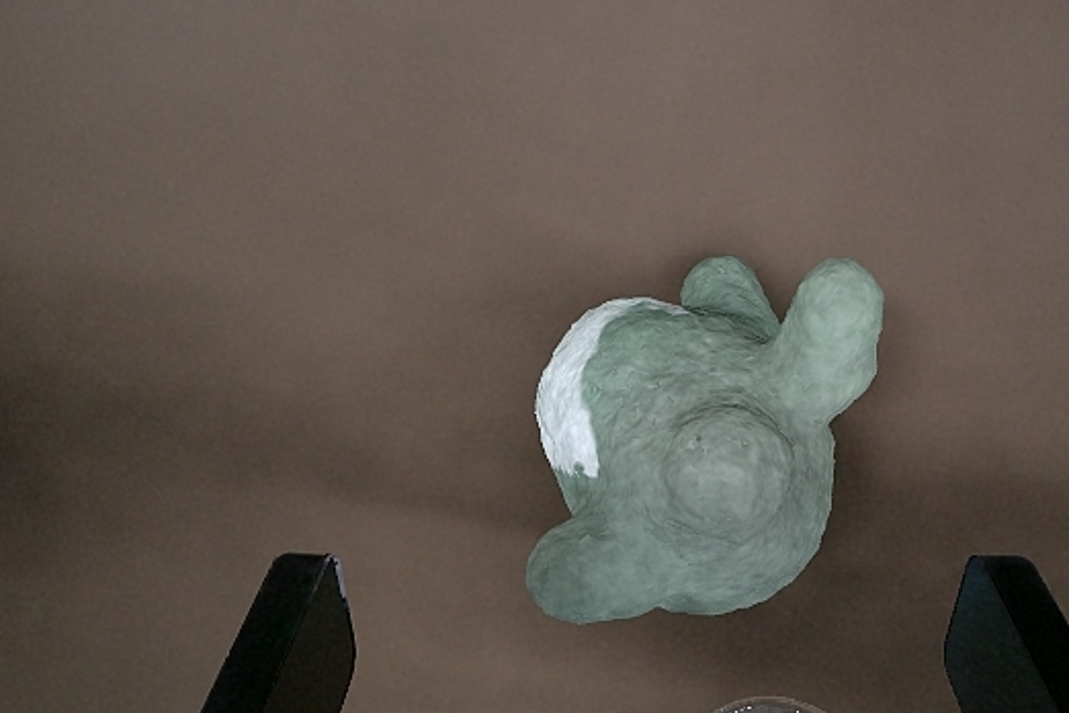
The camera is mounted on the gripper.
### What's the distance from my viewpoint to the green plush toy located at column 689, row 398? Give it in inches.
7.1 in

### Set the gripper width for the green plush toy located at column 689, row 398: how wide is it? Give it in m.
0.070 m

